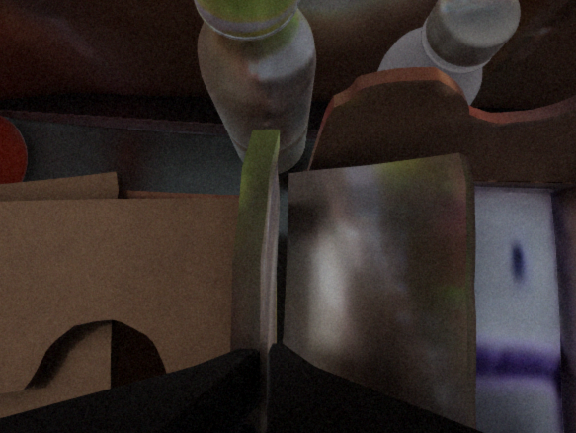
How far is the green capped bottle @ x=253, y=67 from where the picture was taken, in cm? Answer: 13.6 cm.
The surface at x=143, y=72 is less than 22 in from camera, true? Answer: Yes.
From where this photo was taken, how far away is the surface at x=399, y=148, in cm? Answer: 11.7 cm.
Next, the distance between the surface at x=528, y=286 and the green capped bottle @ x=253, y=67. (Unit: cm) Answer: 13.8 cm.
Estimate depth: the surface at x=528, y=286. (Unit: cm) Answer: 14.5 cm.
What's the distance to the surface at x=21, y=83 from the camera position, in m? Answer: 0.265 m.
